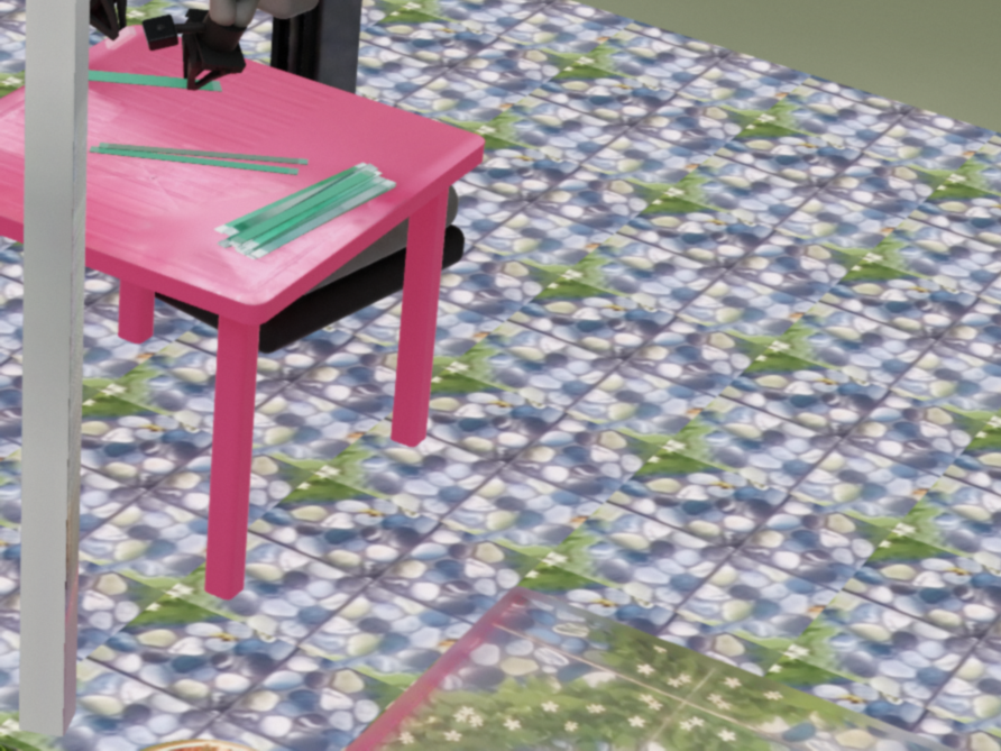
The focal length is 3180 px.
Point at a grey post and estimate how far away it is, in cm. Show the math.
Position in the image: (51, 450)
Edge pixels: (22, 312), (84, 312)
Size in the image = 84 - 22 = 62 px
True size ≈ 8.0 cm
Distance from the camera = focal length × true size / size in the image = 3180 × 8.0 / 62 = 410.3 cm
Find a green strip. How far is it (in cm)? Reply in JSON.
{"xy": [182, 83], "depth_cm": 449.5}
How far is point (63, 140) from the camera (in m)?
3.755
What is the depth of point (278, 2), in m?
4.945
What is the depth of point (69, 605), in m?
4.091
